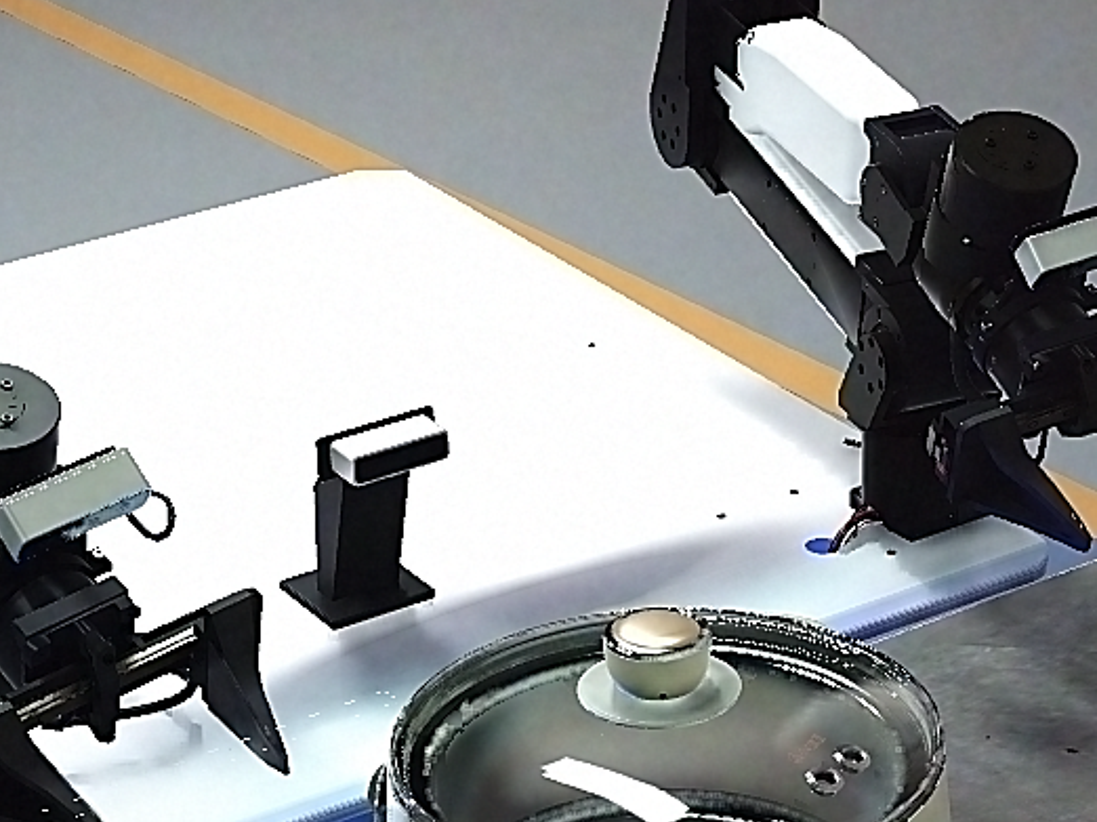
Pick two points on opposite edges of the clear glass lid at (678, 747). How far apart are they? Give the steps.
Physical size ≈ 23.5 cm
Edge pixels: (389, 747), (943, 747)
Size in the image = 943 − 389 = 554 px
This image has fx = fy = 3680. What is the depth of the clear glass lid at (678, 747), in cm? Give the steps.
Depth = focal length × physical size ÷ size in the image = 3680 × 23.5 ÷ 554 = 156.1 cm
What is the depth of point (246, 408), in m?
2.229
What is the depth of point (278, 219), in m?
2.488
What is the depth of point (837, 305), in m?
2.047
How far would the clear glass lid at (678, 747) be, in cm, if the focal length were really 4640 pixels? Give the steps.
Depth = focal length × physical size ÷ size in the image = 4640 × 23.5 ÷ 554 = 196.8 cm
